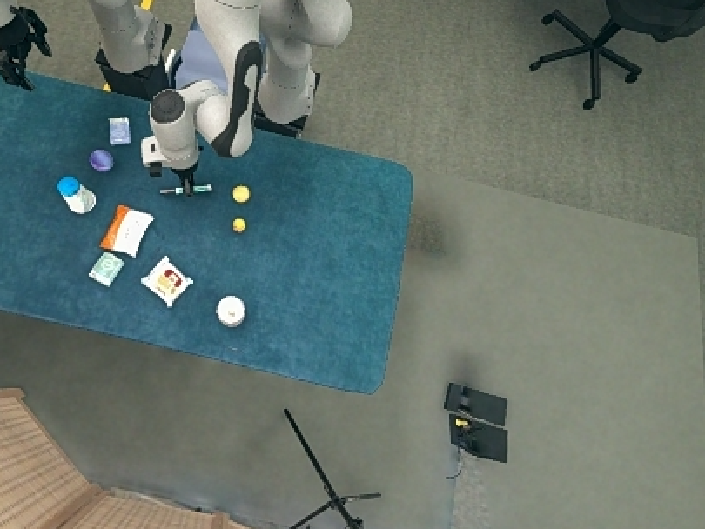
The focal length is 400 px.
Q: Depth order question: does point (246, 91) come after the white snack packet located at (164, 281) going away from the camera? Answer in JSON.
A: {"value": false}
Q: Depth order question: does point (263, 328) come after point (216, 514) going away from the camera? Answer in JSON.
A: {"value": false}
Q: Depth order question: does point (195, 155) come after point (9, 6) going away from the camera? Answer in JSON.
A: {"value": true}
